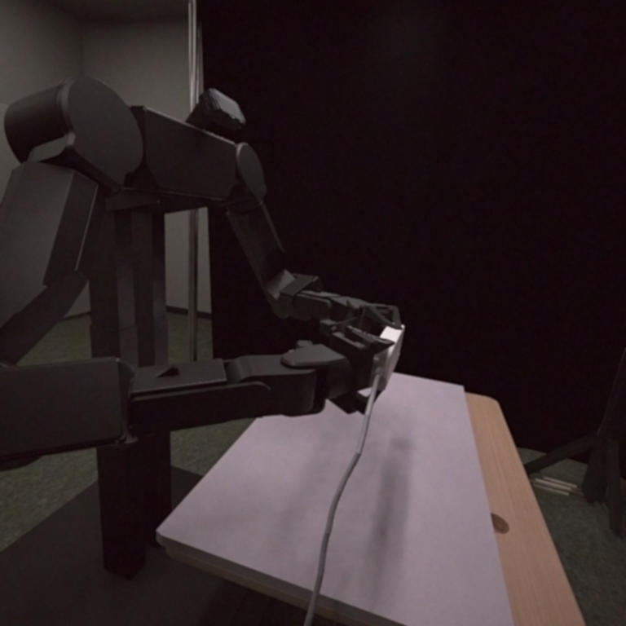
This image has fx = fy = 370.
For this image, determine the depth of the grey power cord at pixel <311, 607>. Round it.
Roughly 0.4 m.

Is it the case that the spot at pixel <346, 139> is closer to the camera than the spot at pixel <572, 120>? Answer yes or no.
No.

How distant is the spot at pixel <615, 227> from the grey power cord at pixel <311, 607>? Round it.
About 1.8 m, straight-line.

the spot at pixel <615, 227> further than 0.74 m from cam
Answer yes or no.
Yes.

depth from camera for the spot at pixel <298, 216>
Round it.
Around 1.9 m.

